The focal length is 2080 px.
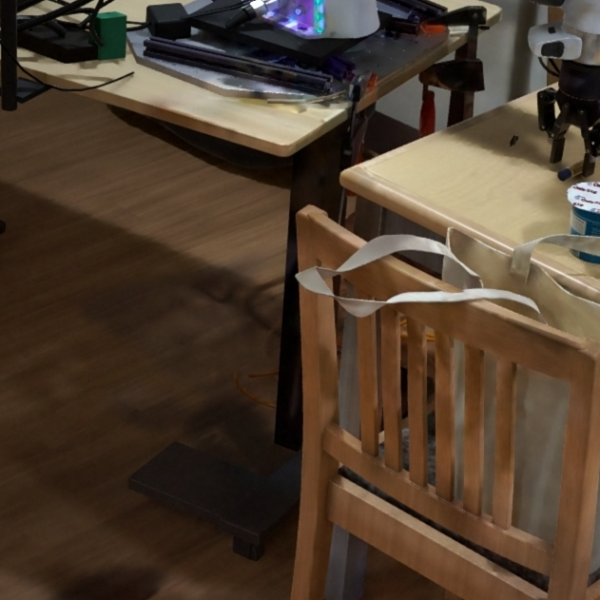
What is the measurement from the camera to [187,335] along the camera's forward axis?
4.043m

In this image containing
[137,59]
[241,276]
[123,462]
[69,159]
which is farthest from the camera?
[69,159]

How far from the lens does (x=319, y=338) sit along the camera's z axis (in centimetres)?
274.4

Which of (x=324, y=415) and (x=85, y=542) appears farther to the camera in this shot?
(x=85, y=542)

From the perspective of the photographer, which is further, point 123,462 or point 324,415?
point 123,462

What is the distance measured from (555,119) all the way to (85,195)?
1716 mm

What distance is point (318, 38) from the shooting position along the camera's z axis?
10.489ft

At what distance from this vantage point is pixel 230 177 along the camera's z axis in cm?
464.2

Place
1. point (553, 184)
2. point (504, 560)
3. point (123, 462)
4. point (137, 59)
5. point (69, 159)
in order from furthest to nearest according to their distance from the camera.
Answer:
point (69, 159) → point (123, 462) → point (137, 59) → point (553, 184) → point (504, 560)

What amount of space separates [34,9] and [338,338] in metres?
1.034

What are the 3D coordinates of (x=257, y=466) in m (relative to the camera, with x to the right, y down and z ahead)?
(-0.076, 0.294, 3.673)

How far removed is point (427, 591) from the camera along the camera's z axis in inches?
133.71

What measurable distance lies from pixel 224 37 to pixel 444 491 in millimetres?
924

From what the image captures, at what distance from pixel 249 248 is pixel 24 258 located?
0.470m

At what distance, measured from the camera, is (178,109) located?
10.015 ft

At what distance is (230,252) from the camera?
14.246ft

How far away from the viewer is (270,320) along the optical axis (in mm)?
4112

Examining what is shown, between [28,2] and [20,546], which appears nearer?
[28,2]

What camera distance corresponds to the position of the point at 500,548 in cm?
266.3

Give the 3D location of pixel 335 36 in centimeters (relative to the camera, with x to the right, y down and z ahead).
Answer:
(5.4, -40.5, 320.2)

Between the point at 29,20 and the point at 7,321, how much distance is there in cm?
105.9

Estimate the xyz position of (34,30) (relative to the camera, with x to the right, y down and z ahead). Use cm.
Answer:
(-40.7, -41.3, 320.3)

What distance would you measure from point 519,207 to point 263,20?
0.577 m
